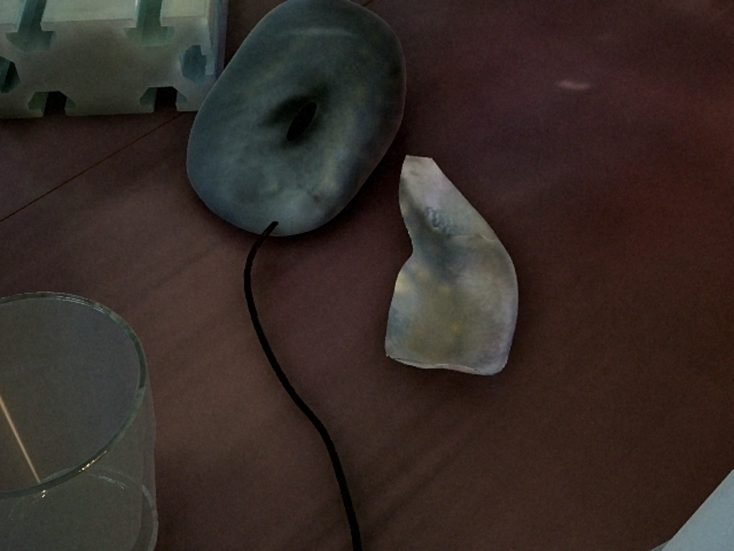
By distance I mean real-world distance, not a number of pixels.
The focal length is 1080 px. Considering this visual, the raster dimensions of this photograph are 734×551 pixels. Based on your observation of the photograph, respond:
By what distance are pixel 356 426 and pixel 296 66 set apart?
0.391 feet

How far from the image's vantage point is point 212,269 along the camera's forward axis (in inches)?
12.79

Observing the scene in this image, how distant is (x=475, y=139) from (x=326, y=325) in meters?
0.09

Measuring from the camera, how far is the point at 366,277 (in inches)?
12.66

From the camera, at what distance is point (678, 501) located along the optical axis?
10.60 inches

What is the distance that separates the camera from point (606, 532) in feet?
0.87

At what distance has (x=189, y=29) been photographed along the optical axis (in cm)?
34.9

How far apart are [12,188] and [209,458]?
0.416ft

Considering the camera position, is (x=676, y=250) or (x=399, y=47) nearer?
(x=676, y=250)

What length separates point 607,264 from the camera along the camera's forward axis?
12.72 inches

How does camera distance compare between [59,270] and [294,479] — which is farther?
[59,270]

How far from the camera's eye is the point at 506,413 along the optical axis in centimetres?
28.8

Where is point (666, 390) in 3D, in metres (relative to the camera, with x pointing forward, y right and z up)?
(0.292, 0.081, -0.031)

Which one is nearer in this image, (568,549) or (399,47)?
(568,549)

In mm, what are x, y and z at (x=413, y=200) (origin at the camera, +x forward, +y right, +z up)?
(326, 14, 23)

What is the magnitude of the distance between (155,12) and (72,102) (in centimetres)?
4.2

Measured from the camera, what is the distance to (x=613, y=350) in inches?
11.86
